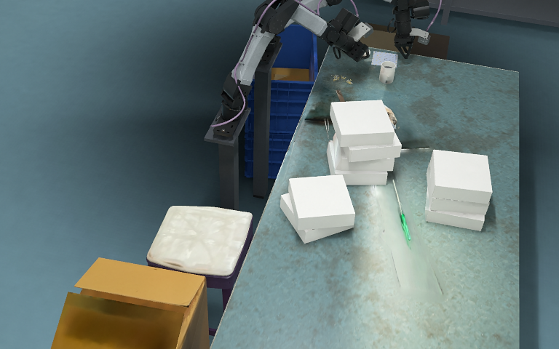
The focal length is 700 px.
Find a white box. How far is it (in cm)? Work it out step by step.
Position in the image: (453, 184)
Edges: (431, 173), (490, 180)
Size in the image = √((490 - 431)² + (180 - 173)²) = 59 px
Physical size ≈ 17.2 cm
Depth = focal length × physical size / size in the image = 700 × 17.2 / 59 = 204.1 cm
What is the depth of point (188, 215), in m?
2.401
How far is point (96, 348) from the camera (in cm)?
194.5
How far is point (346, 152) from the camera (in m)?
2.160
